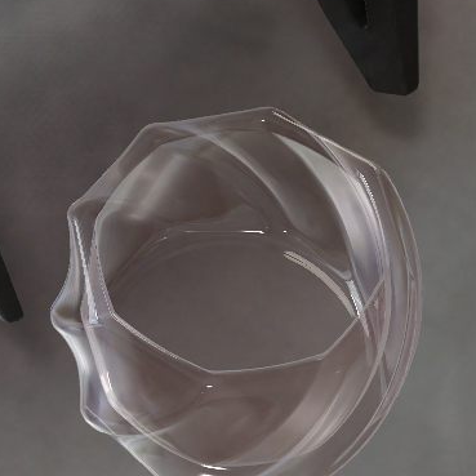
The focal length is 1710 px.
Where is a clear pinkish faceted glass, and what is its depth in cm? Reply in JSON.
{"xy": [234, 253], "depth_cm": 35.9}
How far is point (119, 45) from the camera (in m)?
0.398
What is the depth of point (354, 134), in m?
0.379
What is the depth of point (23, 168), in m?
0.383
